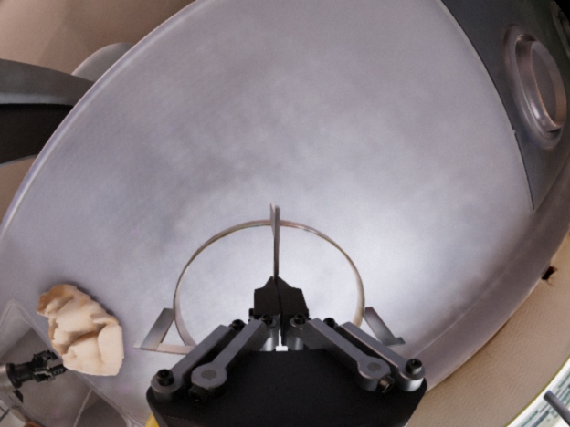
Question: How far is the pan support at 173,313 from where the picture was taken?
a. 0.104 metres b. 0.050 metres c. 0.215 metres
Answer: c

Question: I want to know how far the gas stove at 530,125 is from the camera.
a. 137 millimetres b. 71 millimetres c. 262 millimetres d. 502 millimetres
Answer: c

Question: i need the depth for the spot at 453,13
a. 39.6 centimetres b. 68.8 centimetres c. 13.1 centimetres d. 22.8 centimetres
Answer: d

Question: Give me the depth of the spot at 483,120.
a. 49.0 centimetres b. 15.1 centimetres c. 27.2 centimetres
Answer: c

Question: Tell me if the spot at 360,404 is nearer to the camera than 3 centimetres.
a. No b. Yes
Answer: a

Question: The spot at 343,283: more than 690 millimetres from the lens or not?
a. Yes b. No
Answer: b

